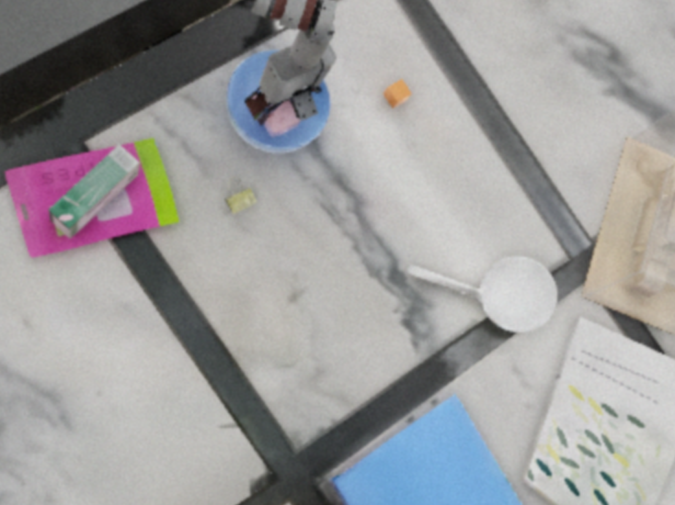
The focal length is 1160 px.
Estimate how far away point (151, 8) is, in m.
1.708
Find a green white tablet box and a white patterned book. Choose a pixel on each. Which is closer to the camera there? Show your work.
Green white tablet box: at (94, 182), depth: about 155.9 cm
White patterned book: at (604, 426), depth: about 175.9 cm
Depths: 155.9 < 175.9
Answer: green white tablet box
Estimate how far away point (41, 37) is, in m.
1.612
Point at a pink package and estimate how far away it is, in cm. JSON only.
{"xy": [153, 210], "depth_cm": 163.1}
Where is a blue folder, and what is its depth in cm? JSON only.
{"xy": [451, 487], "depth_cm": 167.8}
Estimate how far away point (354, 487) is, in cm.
162.8
